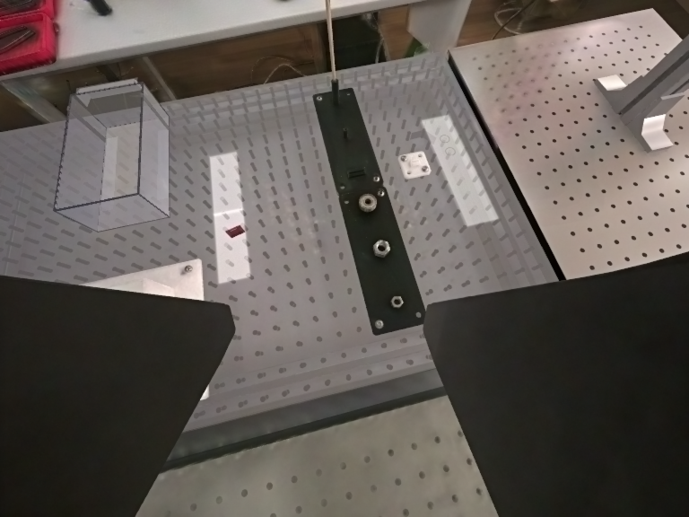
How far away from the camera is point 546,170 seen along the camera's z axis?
404 millimetres

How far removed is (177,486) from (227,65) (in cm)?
195.3

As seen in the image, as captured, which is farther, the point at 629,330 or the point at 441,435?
the point at 441,435

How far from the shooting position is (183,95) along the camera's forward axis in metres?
1.505

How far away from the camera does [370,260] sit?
13.99 inches

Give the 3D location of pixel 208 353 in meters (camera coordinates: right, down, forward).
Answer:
(-0.038, 0.026, 0.076)

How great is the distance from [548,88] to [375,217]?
0.387m

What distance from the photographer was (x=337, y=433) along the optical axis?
0.283 m

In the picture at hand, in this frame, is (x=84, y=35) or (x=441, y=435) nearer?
(x=441, y=435)

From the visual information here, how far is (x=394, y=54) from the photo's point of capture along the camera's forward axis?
1582mm

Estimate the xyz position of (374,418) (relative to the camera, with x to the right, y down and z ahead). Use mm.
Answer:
(32, 169, 286)

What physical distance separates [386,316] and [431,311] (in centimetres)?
25.4

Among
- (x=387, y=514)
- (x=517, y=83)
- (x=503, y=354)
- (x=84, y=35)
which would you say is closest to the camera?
(x=503, y=354)

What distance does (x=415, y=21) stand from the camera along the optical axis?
0.717 metres

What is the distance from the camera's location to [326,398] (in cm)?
35.6

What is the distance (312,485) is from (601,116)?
2.151ft

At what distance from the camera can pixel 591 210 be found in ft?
1.248
